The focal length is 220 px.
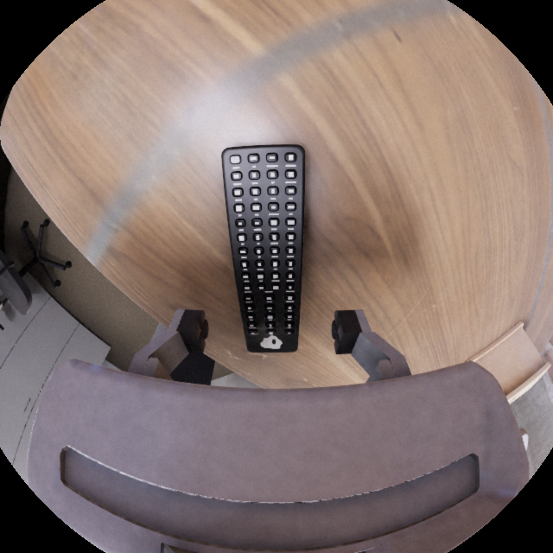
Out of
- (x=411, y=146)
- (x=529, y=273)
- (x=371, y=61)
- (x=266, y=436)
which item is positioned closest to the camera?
(x=266, y=436)

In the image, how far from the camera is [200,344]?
0.105 m

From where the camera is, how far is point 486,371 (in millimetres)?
60

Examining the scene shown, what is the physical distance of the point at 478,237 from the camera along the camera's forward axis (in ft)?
0.472

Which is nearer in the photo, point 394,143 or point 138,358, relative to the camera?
point 138,358

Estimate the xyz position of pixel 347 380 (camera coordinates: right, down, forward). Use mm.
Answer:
(98, 143, 274)

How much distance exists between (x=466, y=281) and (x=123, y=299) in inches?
70.25

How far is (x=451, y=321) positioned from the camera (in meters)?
0.210

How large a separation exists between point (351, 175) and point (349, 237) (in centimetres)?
4.4

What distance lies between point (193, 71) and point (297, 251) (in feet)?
0.430

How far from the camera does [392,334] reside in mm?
217

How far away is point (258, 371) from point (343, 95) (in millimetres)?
277

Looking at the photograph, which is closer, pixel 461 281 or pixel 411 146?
pixel 411 146

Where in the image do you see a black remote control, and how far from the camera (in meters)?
(266,189), 0.115 meters

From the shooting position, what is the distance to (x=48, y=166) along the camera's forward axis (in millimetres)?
103

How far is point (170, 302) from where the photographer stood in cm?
18.9

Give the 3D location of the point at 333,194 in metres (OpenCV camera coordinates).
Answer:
(0.036, -0.052, 0.133)

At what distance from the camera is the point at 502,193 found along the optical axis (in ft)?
0.382
